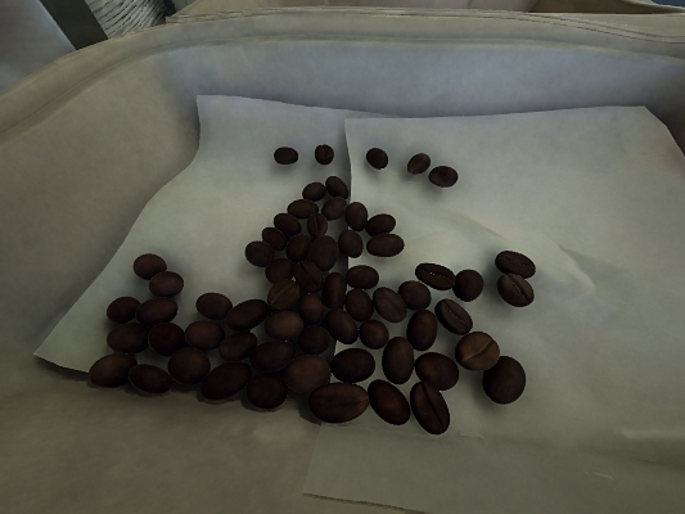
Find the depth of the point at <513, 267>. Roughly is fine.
Close to 8 cm.

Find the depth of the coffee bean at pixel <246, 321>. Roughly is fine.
Close to 7 cm.

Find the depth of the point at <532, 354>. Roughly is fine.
Close to 7 cm.

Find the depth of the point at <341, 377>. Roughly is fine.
Close to 6 cm.

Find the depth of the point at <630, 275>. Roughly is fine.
Close to 8 cm.

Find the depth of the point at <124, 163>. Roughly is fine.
Close to 9 cm.

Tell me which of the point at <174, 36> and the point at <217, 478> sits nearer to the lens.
The point at <217, 478> sits closer.

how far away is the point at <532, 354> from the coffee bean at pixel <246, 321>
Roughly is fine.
They're about 8 cm apart.

